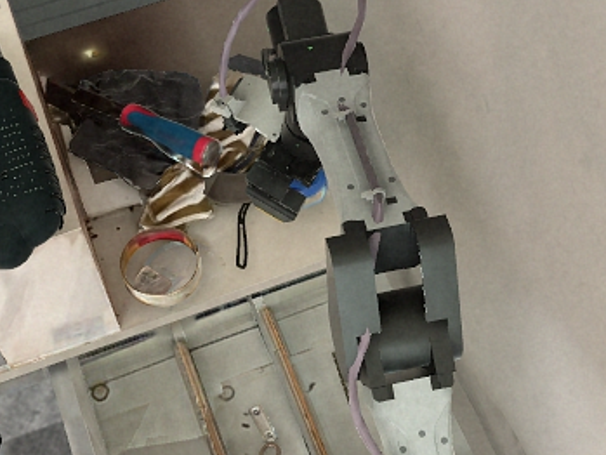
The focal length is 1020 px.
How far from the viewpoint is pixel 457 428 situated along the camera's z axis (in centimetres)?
105.1

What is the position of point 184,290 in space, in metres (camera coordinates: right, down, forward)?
(-0.124, 0.066, 1.074)

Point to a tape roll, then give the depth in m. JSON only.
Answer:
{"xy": [181, 237], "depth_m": 1.111}

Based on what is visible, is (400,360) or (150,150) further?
(150,150)

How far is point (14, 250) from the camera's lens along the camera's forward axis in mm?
831

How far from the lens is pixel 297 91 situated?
0.856 metres

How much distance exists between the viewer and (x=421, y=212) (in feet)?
2.466

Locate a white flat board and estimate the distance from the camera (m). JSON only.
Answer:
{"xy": [94, 204], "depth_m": 1.134}

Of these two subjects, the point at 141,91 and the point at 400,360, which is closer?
the point at 400,360

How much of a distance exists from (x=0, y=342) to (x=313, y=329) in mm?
422

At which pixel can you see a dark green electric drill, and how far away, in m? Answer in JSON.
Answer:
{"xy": [7, 131], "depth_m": 0.866}

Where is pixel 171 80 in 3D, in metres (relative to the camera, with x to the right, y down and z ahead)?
(-0.153, -0.170, 1.185)

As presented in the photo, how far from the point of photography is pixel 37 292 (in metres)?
0.944

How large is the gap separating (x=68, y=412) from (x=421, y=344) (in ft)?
1.505

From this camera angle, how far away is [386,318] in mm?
764

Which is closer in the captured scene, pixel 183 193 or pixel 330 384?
pixel 183 193

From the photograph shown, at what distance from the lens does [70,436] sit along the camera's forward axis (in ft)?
3.448

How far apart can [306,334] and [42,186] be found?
518mm

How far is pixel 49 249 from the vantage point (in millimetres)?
892

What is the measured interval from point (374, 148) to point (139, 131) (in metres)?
0.399
